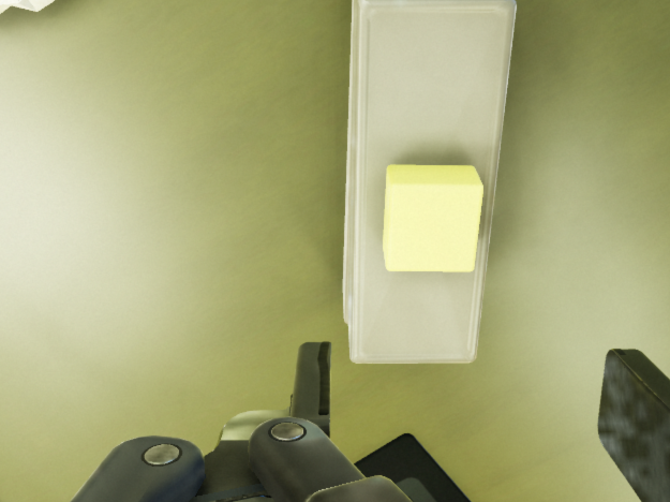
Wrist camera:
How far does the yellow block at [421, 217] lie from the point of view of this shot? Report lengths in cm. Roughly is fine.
The camera is 23 cm from the yellow block at [421, 217].
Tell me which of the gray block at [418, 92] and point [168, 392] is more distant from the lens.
Point [168, 392], I'd say.
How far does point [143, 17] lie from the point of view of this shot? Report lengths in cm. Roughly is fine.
Around 28 cm.
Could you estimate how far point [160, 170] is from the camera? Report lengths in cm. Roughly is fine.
Maybe 30 cm.
